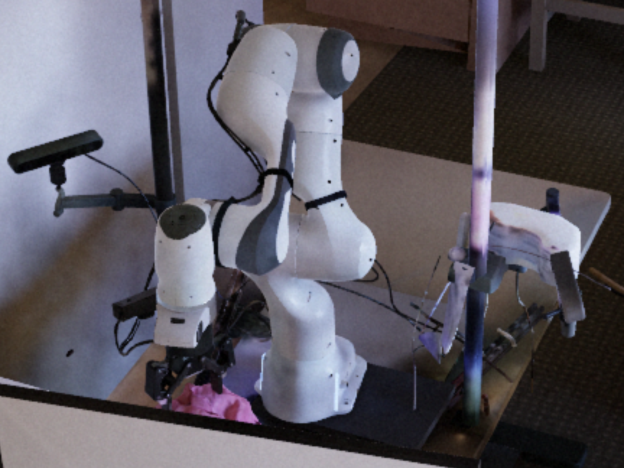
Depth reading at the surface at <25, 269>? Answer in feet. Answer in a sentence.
The surface at <25, 269> sits about 13.1 ft away.

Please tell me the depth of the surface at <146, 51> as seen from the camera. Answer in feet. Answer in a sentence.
The camera is 10.5 ft from the surface at <146, 51>.

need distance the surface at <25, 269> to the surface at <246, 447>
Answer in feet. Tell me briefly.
Roughly 6.3 ft in a straight line.

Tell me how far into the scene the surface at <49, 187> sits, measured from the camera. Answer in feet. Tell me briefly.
13.2 ft from the camera.

